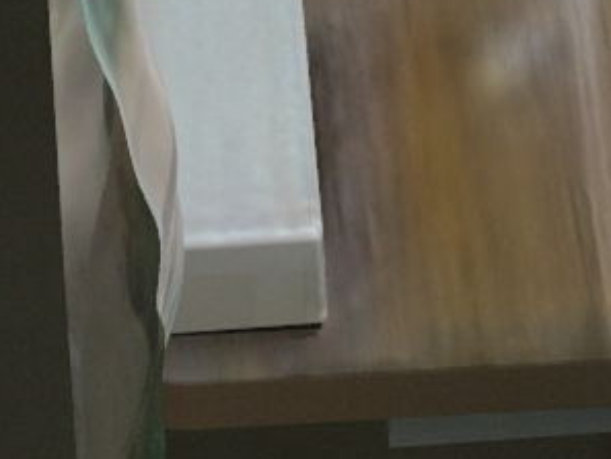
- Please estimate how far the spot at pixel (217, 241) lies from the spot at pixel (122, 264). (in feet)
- 0.3 feet
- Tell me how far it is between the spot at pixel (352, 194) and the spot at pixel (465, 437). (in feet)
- 0.3 feet
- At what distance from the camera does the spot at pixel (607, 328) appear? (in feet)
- 5.3 feet
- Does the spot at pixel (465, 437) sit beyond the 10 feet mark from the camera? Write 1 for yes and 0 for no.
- 0
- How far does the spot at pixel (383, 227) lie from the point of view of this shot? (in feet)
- 5.4 feet
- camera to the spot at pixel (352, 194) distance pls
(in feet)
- 5.4 feet
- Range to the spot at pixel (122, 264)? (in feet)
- 4.9 feet
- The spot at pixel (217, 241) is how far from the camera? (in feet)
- 5.2 feet
